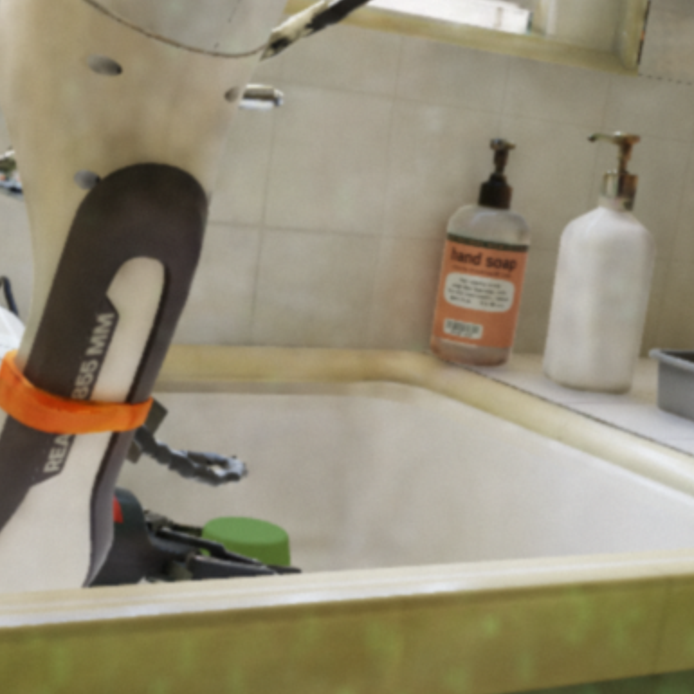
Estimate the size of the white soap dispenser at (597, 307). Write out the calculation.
Actual size ≈ 14.3 cm
Edge pixels: (584, 390), (614, 209)
Apparent size = √((614 - 584)² + (390 - 209)²) = 183 px
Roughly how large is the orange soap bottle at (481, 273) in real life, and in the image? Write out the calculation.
Actual size ≈ 12.5 cm
Edge pixels: (468, 363), (492, 209)
Apparent size = √((492 - 468)² + (363 - 209)²) = 156 px
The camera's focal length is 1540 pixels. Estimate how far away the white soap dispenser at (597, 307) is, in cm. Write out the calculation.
Distance from the camera = focal length · actual size / apparent size = 1540 · 14.3 / 183 = 120.3 cm
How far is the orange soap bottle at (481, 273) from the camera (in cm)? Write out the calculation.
Distance from the camera = focal length · actual size / apparent size = 1540 · 12.5 / 156 = 123.4 cm
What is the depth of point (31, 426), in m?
0.670
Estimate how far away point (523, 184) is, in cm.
131.2
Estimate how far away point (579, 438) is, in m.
1.114
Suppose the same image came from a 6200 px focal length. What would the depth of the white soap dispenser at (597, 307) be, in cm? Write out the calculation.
Distance from the camera = focal length · actual size / apparent size = 6200 · 14.3 / 183 = 484.5 cm
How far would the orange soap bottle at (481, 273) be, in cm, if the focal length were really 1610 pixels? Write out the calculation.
Distance from the camera = focal length · actual size / apparent size = 1610 · 12.5 / 156 = 129.0 cm
